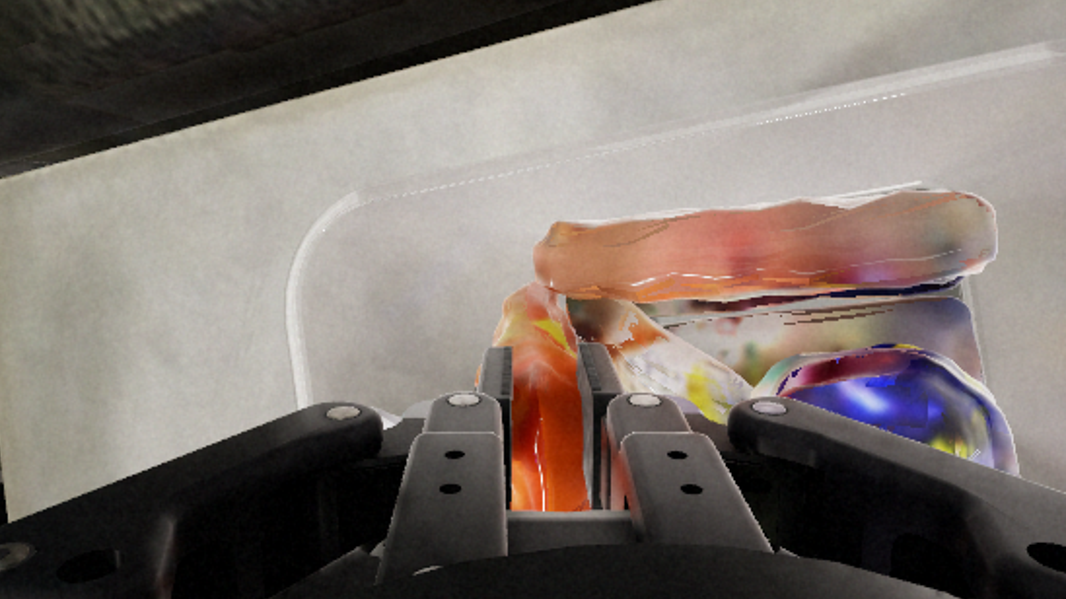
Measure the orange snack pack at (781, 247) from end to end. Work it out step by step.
Actual size ~ 11.3 cm
Edges: (533, 266), (997, 231)
Size in pixels = sqrt((997 - 533)**2 + (266 - 231)**2) = 465 px
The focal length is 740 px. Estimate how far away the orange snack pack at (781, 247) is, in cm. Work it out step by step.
Distance from the camera = focal length * actual size / size in pixels = 740 * 11.3 / 465 = 18.0 cm
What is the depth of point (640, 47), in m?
0.276
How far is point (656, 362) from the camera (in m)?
0.221
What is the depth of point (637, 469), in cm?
8.7
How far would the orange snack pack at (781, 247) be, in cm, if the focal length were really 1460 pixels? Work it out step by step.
Distance from the camera = focal length * actual size / size in pixels = 1460 * 11.3 / 465 = 35.5 cm
